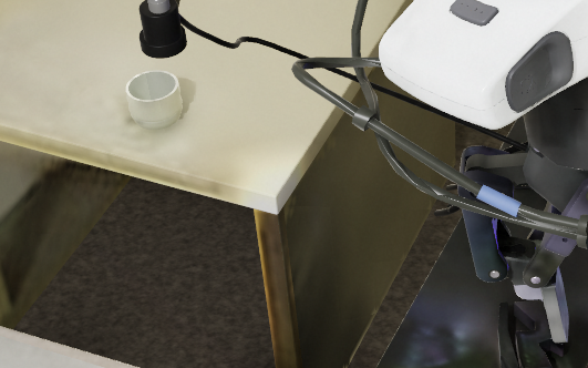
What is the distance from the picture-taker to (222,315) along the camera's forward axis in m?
2.169

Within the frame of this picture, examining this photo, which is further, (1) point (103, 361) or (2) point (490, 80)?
(1) point (103, 361)

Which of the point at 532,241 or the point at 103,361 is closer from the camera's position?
the point at 532,241

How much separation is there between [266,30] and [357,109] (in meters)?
1.357

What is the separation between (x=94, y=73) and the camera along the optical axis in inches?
73.95

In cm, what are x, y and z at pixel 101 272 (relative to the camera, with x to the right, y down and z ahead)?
(-29.0, 13.3, 226.3)

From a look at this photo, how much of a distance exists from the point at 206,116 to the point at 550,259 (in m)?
1.178

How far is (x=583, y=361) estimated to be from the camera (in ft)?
3.503

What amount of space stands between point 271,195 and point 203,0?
420 millimetres

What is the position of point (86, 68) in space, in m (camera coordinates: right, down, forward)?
(-0.261, -0.147, 1.889)

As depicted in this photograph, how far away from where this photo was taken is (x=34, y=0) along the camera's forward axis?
2.019m

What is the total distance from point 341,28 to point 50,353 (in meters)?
0.908

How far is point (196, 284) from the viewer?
222.3 centimetres

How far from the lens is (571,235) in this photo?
1.834 feet

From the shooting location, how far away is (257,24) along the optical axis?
6.338ft

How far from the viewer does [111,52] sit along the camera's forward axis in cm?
191.1
